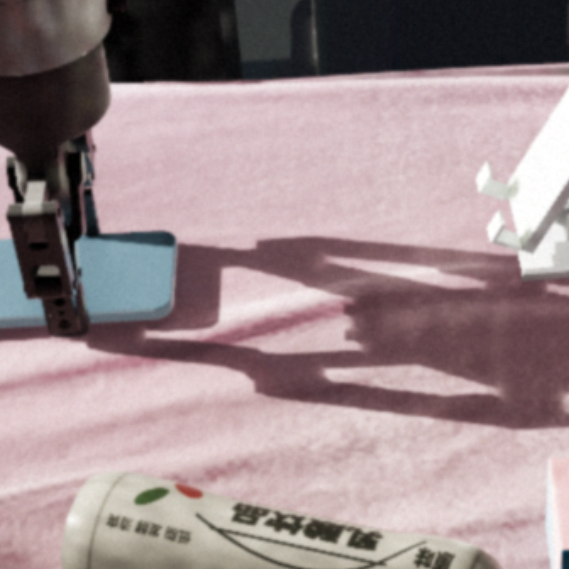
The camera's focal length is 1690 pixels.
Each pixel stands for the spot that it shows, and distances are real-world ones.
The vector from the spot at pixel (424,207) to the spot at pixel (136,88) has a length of 234 mm.
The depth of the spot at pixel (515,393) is 864 mm.
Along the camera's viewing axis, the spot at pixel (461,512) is 803 mm out.
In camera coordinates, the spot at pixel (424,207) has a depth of 989 mm.
